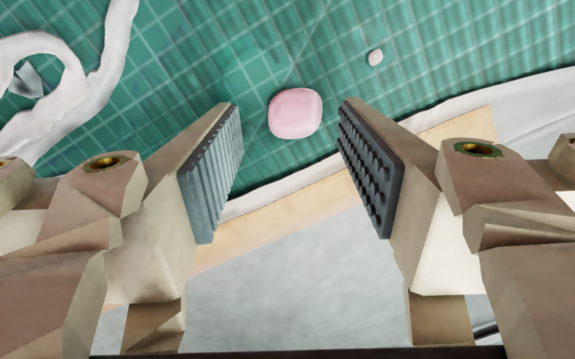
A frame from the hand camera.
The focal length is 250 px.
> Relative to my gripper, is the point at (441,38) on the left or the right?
right
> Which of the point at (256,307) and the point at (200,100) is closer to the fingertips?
point at (200,100)
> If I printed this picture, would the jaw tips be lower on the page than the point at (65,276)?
no
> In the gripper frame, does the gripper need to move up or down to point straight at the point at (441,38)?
up
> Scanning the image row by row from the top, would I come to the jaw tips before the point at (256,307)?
yes
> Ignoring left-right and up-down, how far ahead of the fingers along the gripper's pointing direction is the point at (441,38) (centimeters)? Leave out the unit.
2.3
